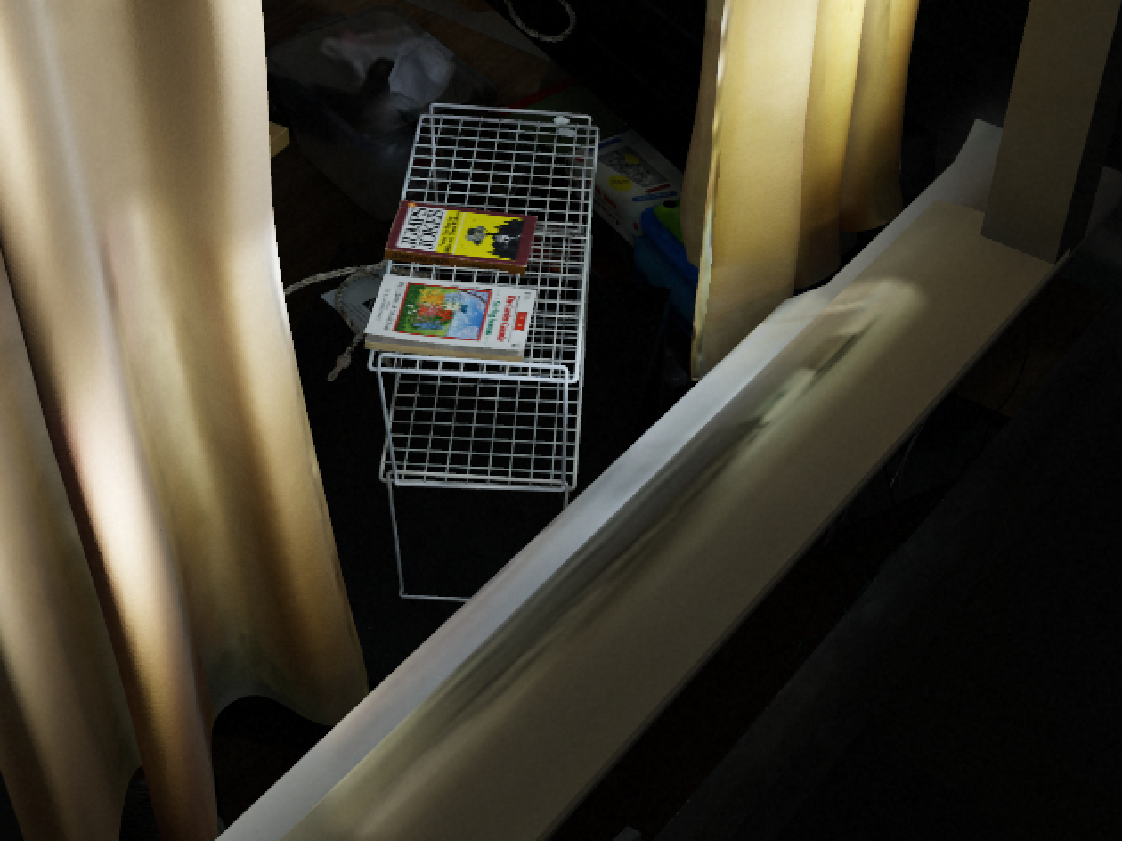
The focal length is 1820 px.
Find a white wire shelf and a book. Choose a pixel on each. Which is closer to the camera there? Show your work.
White wire shelf: at (567, 130), depth: about 253.0 cm
Book: at (446, 323), depth: about 220.8 cm
Compare the depths: 220.8 < 253.0
Closer: book
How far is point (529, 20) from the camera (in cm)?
329.6
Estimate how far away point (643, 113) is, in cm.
308.8
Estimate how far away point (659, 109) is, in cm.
309.7
